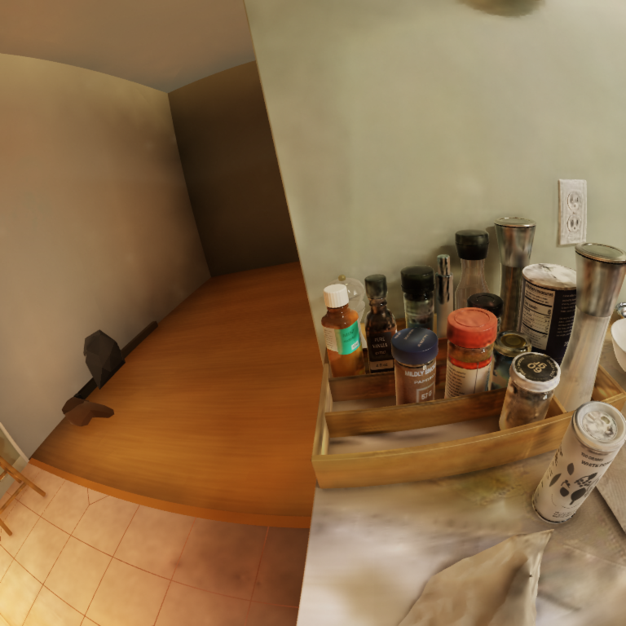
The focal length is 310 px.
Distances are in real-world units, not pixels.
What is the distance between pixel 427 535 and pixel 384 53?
0.57m

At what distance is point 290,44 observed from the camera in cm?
31.6

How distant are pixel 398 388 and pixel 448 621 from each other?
0.24 metres

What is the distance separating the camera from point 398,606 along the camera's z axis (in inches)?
6.02

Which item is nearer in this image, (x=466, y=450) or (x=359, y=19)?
(x=466, y=450)

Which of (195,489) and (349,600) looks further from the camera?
(195,489)

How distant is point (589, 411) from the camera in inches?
6.18

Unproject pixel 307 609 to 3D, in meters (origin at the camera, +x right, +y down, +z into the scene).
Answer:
(-0.004, 0.238, 0.163)

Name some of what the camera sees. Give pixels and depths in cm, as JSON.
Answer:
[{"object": "dark jar", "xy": [414, 279], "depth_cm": 38.5}, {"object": "bottle", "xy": [337, 337], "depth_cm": 36.8}, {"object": "white shaker", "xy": [587, 443], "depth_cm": 13.5}]

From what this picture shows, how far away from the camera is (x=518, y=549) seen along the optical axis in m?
0.13

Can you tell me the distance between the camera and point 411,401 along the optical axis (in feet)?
1.01

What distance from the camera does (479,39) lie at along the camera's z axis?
0.27 meters

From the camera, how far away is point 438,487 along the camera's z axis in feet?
0.82

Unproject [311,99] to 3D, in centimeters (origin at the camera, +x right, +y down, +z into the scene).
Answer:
(-0.2, -29.8, 35.3)

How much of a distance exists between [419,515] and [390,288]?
1.082 ft

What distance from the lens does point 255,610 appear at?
0.70 meters

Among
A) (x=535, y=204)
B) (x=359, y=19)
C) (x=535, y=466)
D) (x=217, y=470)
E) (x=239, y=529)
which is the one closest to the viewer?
(x=535, y=466)

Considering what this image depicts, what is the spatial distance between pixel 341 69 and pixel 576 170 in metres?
0.41
